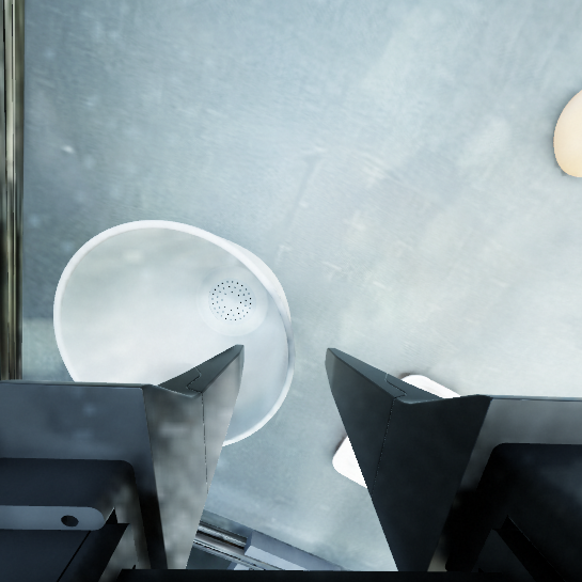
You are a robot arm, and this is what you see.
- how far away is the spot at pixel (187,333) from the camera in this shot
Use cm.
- ~18.7 cm
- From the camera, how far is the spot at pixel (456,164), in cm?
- ~18.8 cm
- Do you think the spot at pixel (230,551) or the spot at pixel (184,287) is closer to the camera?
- the spot at pixel (184,287)
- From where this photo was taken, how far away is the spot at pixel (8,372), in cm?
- ~21.0 cm
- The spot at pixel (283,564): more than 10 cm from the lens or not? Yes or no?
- yes
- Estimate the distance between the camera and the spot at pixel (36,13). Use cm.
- ~16.9 cm
